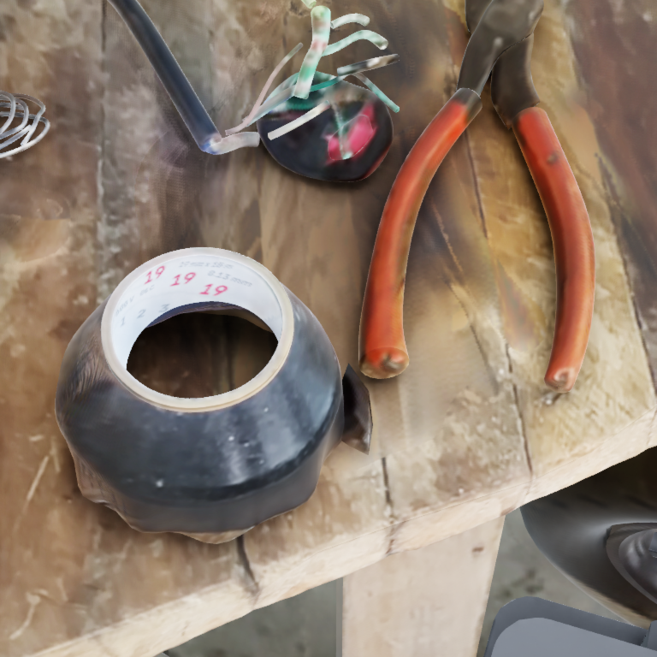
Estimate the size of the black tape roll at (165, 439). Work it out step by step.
Actual size ≈ 8.2 cm
Edge pixels: (78, 487), (316, 317)
Size in the image = √((316 - 78)² + (487 - 317)²) = 292 px
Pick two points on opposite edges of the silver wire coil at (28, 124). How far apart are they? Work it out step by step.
Actual size ≈ 1.5 cm
Edge pixels: (5, 124), (49, 124)
Size in the image = 49 - 5 = 44 px
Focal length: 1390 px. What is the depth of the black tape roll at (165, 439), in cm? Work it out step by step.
Depth = focal length × actual size / size in the image = 1390 × 8.2 / 292 = 39.0 cm
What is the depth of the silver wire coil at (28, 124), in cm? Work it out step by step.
Depth = focal length × actual size / size in the image = 1390 × 1.5 / 44 = 47.4 cm
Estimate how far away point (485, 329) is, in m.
0.43
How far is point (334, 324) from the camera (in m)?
0.43
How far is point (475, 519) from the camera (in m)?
0.41
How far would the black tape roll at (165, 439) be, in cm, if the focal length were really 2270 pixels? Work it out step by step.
Depth = focal length × actual size / size in the image = 2270 × 8.2 / 292 = 63.7 cm
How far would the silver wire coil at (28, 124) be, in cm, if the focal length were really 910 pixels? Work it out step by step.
Depth = focal length × actual size / size in the image = 910 × 1.5 / 44 = 31.0 cm
